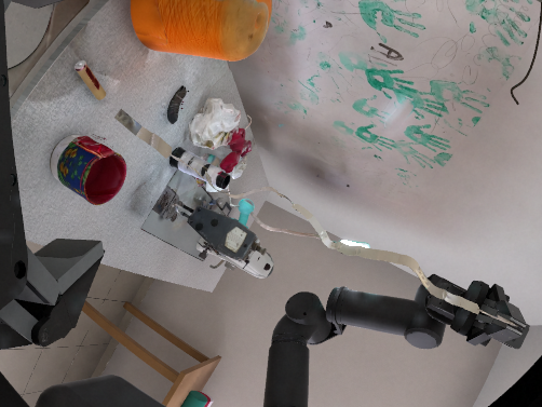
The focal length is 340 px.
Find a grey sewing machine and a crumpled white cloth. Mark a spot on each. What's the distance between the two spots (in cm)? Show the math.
Grey sewing machine: pixel (238, 241), depth ≈ 73.8 cm
Crumpled white cloth: pixel (208, 133), depth ≈ 70.8 cm
Offset across the image ≈ 23.9 cm
Depth offset = 73.8 − 70.8 = 3.0 cm
Straight-line distance = √(offset across the image² + depth offset²) = √(23.9² + 3.0²) = 24.1 cm
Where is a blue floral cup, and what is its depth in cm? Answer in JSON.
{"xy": [73, 162], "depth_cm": 41.0}
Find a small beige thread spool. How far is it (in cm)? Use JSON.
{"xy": [91, 82], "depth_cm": 41.5}
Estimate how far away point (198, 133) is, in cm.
71.4
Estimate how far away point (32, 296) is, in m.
0.098
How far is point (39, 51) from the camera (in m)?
0.344
